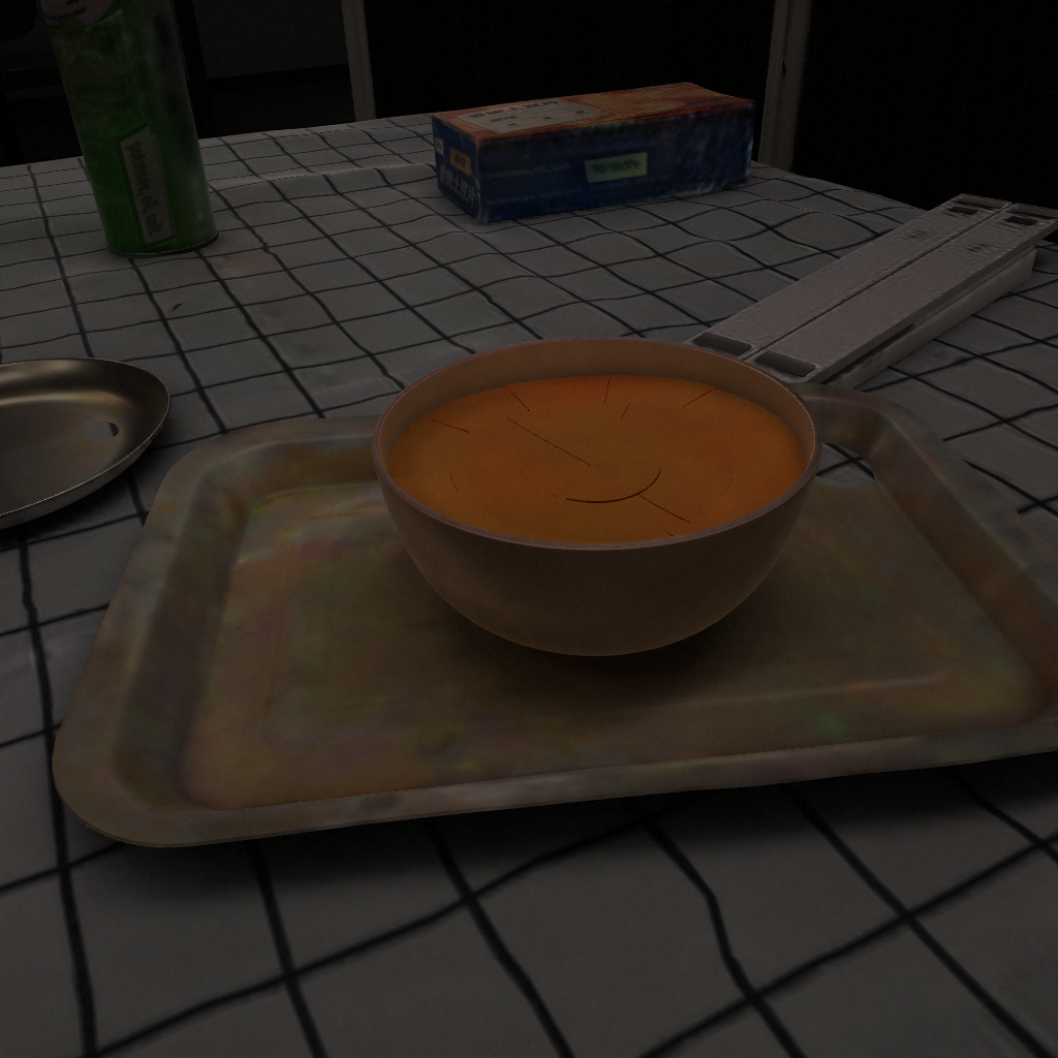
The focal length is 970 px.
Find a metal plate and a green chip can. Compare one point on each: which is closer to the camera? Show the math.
Metal plate: at (57, 413), depth ≈ 40.1 cm
Green chip can: at (135, 57), depth ≈ 52.2 cm
Compare the depths: 40.1 < 52.2
Answer: metal plate
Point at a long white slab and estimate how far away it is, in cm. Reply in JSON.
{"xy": [826, 336], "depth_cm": 40.3}
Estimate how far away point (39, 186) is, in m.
0.728
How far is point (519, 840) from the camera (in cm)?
21.7
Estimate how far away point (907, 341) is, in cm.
42.1
